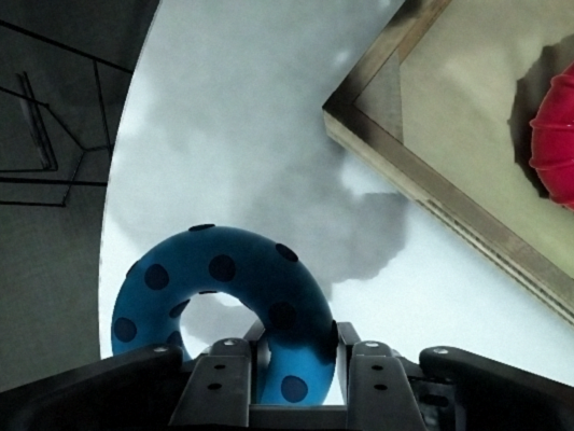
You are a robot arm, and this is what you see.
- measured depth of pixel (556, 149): 14.0 centimeters
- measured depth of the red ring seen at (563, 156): 13.9 centimeters
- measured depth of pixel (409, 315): 18.3 centimeters
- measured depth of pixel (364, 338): 18.8 centimeters
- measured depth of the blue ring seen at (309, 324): 11.3 centimeters
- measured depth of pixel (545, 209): 16.5 centimeters
